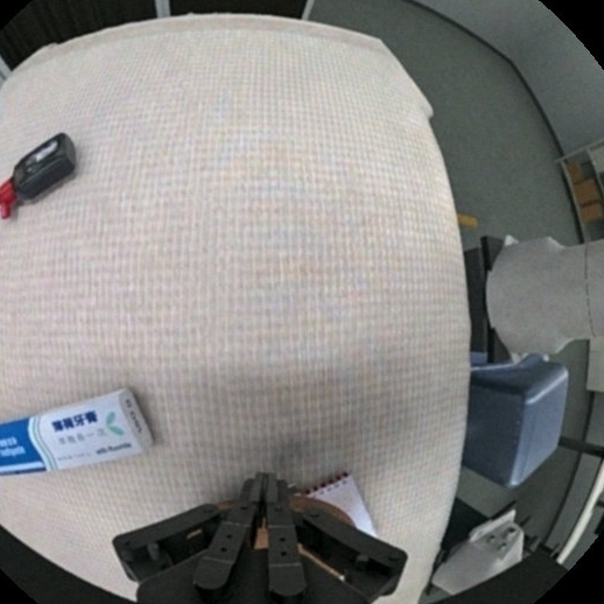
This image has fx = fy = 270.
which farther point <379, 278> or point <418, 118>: point <418, 118>
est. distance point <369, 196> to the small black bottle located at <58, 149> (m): 0.322
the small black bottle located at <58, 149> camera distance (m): 0.152
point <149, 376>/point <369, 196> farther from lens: point <369, 196>
